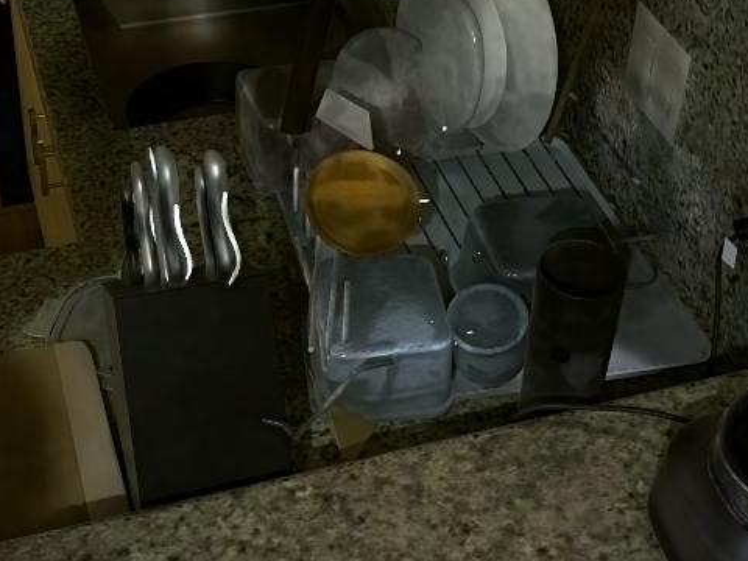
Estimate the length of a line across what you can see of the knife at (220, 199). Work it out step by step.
True span ≈ 11.5 cm
Endpoints: (214, 149), (231, 286)
Span in pixels = √((231 − 214)² + (286 − 149)²) = 138 px
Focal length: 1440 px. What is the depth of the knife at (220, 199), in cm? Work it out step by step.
Depth = focal length × true span / span in pixels = 1440 × 11.5 / 138 = 120.0 cm
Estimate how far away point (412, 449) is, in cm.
120.7
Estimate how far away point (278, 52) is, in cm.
222.5
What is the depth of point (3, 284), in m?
1.50
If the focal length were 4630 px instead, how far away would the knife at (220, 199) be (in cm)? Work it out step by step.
Depth = focal length × true span / span in pixels = 4630 × 11.5 / 138 = 385.8 cm
